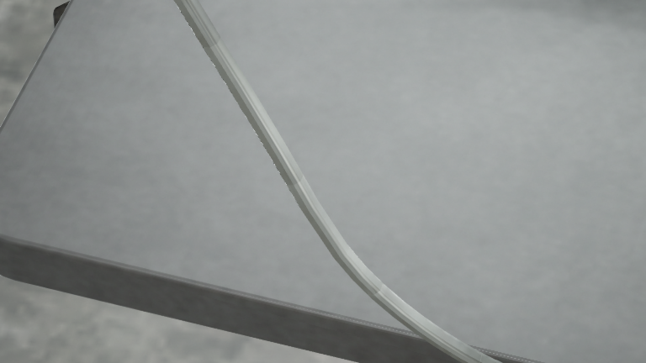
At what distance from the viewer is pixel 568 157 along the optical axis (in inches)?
32.16

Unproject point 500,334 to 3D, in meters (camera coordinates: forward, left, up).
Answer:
(0.770, -0.054, -0.046)

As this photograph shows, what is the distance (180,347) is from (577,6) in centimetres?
116.0

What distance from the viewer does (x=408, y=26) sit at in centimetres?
85.9

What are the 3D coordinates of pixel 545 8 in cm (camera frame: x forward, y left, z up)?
(86.2, -7.5, 5.9)

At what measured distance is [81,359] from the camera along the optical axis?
6.507ft

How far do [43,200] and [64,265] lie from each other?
0.080 feet

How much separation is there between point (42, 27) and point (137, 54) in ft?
4.562

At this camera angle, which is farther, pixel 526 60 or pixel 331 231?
pixel 526 60

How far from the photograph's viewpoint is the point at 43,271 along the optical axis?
808 mm

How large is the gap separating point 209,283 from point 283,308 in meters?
0.025

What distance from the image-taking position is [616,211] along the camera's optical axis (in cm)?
80.1

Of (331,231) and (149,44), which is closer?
(331,231)

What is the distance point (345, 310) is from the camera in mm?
778

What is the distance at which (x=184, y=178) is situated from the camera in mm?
817

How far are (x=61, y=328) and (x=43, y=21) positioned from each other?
348 millimetres

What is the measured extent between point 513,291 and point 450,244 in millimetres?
27

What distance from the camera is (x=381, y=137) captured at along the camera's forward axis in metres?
0.826

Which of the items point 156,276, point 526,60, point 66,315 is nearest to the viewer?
point 156,276

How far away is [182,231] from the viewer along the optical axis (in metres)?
0.802

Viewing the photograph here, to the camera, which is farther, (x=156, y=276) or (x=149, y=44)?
(x=149, y=44)

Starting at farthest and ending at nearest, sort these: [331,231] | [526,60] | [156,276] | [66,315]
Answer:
1. [66,315]
2. [526,60]
3. [156,276]
4. [331,231]

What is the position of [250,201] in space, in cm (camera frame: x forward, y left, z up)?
(80.9, 2.3, -0.6)
